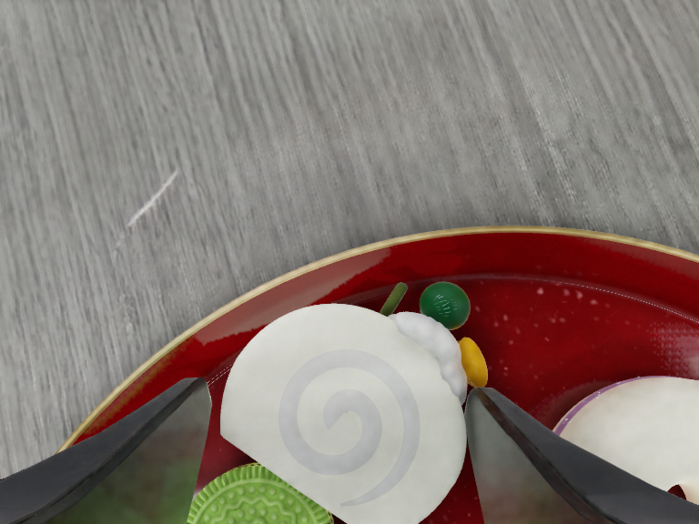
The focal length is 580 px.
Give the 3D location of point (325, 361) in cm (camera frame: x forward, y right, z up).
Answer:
(14.4, -0.6, -2.5)

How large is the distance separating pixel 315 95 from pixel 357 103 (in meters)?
0.01

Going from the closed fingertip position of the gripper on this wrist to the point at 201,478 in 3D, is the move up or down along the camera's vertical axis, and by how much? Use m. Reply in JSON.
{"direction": "down", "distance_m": 0.036}

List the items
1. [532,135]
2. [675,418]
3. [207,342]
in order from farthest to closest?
[532,135], [207,342], [675,418]

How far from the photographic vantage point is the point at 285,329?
14.6cm

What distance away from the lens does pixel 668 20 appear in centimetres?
20.6

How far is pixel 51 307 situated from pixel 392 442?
0.12 meters

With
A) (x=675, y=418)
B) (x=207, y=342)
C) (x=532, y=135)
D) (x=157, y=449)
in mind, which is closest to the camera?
(x=157, y=449)

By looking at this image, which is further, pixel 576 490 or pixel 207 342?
pixel 207 342

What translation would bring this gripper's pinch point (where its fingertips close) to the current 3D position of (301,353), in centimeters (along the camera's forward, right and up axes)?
(0.3, -0.8, 0.6)

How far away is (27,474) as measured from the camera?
0.291 feet

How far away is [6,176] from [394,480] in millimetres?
162

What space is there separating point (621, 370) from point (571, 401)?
0.02 metres

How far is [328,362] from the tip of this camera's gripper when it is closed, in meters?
0.005

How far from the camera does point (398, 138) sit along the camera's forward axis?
0.20 metres

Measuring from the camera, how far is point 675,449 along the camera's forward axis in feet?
0.45

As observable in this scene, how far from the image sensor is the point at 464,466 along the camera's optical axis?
0.562 feet

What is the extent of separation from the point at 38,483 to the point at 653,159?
0.641 feet

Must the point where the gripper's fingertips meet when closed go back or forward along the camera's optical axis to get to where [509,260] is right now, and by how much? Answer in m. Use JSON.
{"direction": "forward", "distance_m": 0.033}

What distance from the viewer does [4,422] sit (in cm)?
18.1

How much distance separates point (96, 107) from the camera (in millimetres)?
203

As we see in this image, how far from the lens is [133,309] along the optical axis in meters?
0.19

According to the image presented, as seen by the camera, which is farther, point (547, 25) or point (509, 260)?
point (547, 25)

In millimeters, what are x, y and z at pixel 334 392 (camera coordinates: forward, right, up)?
(142, -4, -32)

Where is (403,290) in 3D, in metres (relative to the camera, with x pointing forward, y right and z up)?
(0.154, 0.014, -0.008)

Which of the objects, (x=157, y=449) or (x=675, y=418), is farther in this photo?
(x=675, y=418)

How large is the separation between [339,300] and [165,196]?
0.07m
